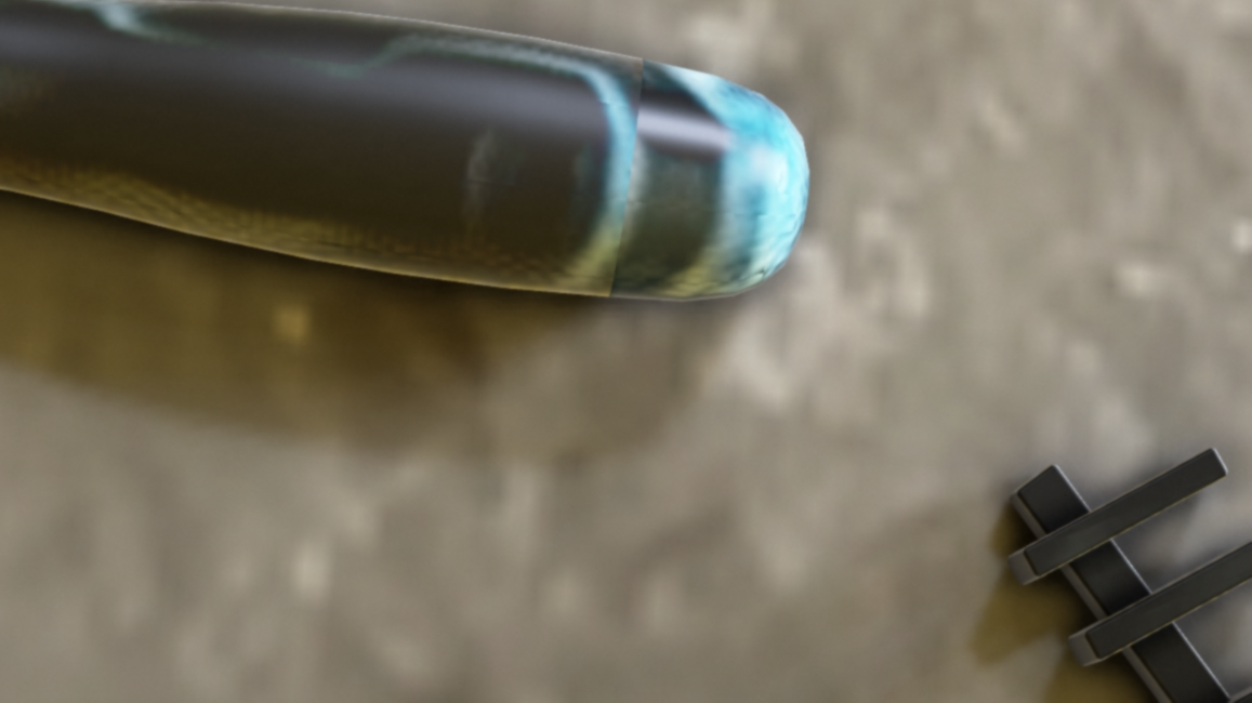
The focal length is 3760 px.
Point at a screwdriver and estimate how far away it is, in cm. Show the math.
Location: (30, 85)
Edges: (314, 259), (347, 11)
Span in pixels = sqrt((347 - 314)^2 + (259 - 11)^2) = 250 px
Real span ≈ 3.0 cm
Depth = focal length * real span / span in pixels = 3760 * 3.0 / 250 = 45.1 cm
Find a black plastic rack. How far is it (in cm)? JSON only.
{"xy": [1070, 541], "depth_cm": 45.1}
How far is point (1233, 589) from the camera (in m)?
0.46
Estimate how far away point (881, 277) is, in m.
0.47
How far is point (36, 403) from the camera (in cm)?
45.7
